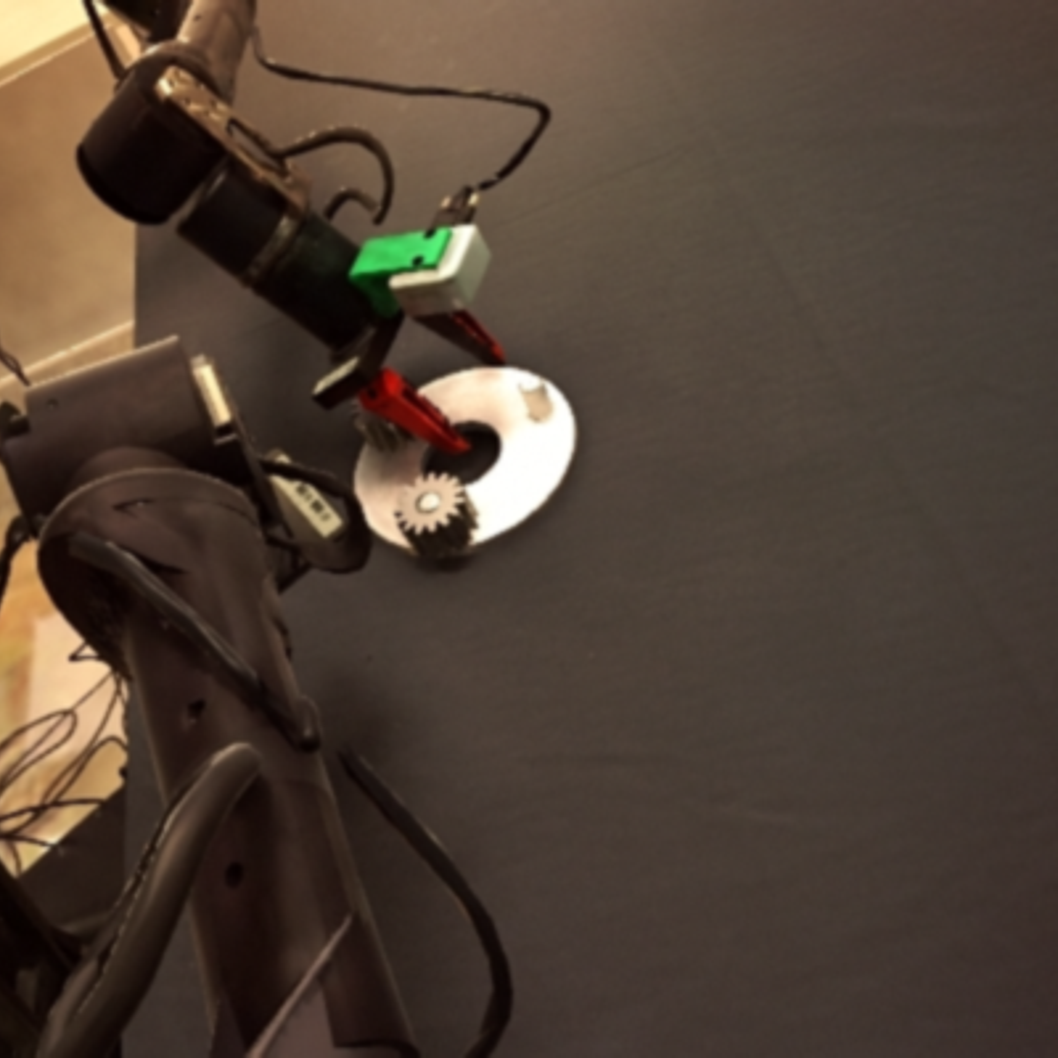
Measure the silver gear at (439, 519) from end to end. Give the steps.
Physical size ≈ 4.5 cm
Endpoints: (415, 483), (459, 549)
Size in pixels = √((459 - 415)² + (549 - 483)²) = 79 px
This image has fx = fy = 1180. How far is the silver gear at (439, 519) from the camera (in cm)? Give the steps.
Distance = focal length · physical size / size in pixels = 1180 · 4.5 / 79 = 67.2 cm
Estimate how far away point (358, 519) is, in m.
0.455
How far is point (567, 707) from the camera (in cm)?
57.7
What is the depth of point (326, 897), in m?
0.249
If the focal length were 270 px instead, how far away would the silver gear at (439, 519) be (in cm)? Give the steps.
Distance = focal length · physical size / size in pixels = 270 · 4.5 / 79 = 15.4 cm
